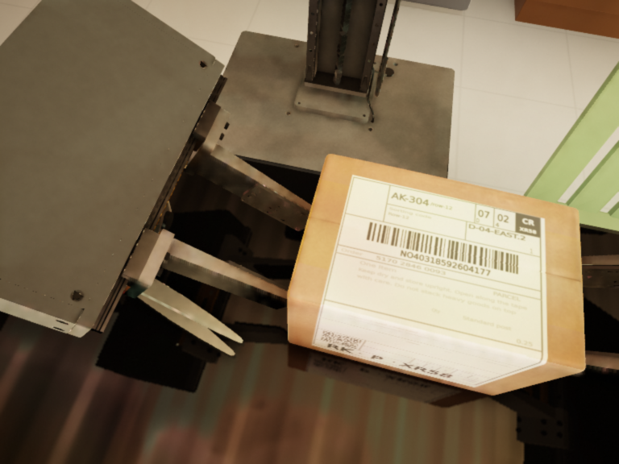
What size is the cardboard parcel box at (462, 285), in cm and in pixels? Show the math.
Real span ≈ 13.4 cm
Opposite edges: (299, 247), (583, 313)
Span in pixels = √((583 - 299)² + (313 - 247)²) = 292 px
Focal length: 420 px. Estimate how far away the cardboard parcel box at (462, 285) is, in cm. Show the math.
Depth = focal length × real span / span in pixels = 420 × 13.4 / 292 = 19.3 cm
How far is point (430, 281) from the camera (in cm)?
19.5
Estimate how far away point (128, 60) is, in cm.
20.4
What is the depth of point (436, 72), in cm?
102.2
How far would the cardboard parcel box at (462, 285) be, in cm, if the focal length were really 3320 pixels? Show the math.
Depth = focal length × real span / span in pixels = 3320 × 13.4 / 292 = 152.4 cm
